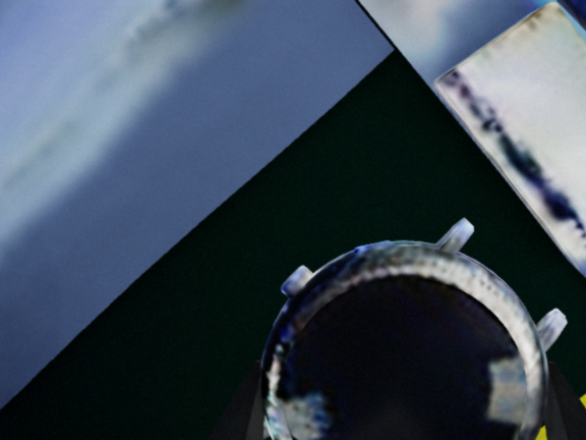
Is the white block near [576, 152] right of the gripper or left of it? right
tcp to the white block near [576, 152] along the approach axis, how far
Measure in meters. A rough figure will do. 0.06 meters
